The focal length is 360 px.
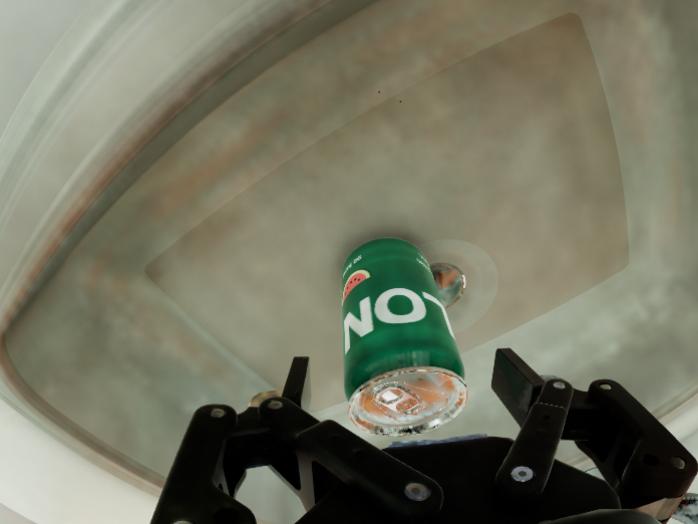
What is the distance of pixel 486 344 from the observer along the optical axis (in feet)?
0.923

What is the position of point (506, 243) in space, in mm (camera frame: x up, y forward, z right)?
(13, 227, 106)

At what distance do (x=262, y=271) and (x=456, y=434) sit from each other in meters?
0.211

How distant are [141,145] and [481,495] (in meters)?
0.116

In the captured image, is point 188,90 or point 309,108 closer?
point 188,90

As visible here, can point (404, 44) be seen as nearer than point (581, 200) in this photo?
Yes

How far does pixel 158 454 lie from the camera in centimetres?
20.6

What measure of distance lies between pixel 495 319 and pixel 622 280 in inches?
4.86

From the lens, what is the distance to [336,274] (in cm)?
23.6

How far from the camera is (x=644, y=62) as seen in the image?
14.0 cm

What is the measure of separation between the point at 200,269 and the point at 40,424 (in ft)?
0.509

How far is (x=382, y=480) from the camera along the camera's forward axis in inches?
2.70

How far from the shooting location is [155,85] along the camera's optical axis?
63mm

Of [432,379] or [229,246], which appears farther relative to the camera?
[229,246]

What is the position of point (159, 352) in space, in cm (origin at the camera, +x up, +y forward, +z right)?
(-7.0, 24.8, -14.7)

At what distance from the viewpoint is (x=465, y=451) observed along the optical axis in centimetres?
8.5

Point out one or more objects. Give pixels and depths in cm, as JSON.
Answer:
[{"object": "green drink can", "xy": [403, 342], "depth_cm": 14.3}]

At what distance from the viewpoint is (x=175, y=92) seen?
2.57 inches
